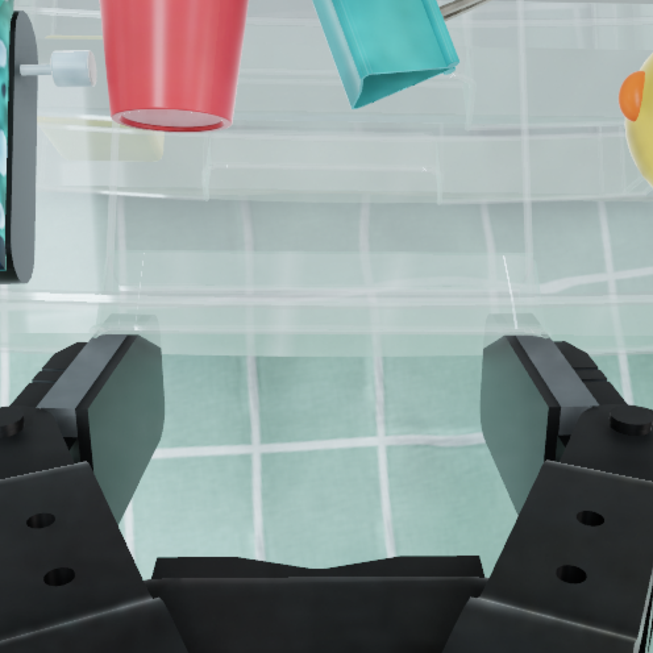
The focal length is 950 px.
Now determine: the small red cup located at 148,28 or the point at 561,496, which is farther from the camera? The small red cup located at 148,28
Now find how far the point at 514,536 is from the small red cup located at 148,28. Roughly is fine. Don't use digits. Ten centimetres
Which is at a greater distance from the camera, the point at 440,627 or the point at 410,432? The point at 410,432
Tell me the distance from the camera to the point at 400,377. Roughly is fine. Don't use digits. Twenty-nine centimetres
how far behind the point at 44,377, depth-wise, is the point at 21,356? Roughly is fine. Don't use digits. Fifteen centimetres
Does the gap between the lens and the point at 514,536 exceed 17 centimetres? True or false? False
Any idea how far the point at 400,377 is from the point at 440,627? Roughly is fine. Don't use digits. Twenty-one centimetres
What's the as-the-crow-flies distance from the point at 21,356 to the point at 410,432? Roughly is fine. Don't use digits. Twelve centimetres
